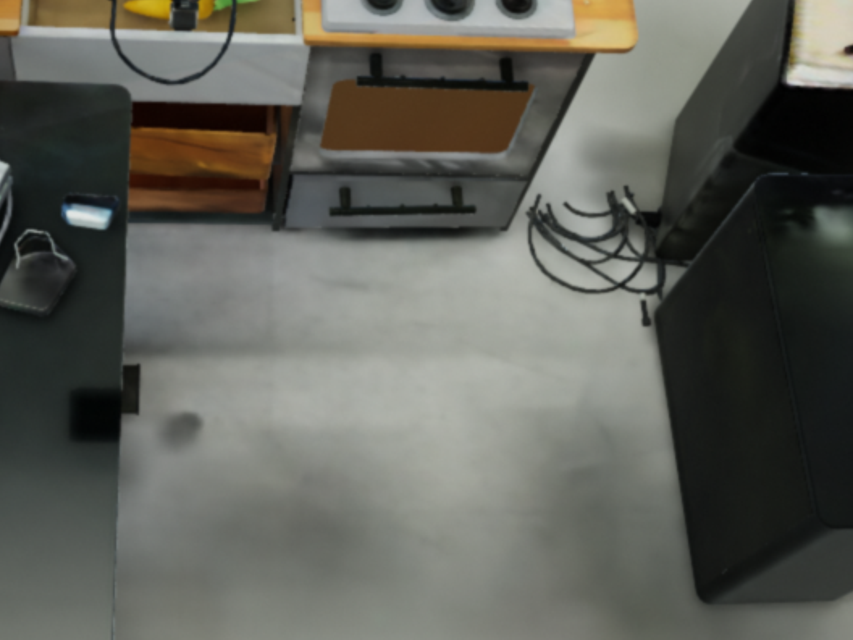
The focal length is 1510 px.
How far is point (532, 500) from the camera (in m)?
2.106
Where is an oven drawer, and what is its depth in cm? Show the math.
Pixel: (317, 191)
Edges: (287, 201), (516, 201)
Span in the image = 516 - 287 = 229 px
Real span ≈ 33.1 cm
Depth = focal length × real span / span in the image = 1510 × 33.1 / 229 = 218.3 cm
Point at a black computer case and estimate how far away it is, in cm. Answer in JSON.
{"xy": [768, 422], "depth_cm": 181.7}
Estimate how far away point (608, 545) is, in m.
2.088
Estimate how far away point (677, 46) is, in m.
2.476
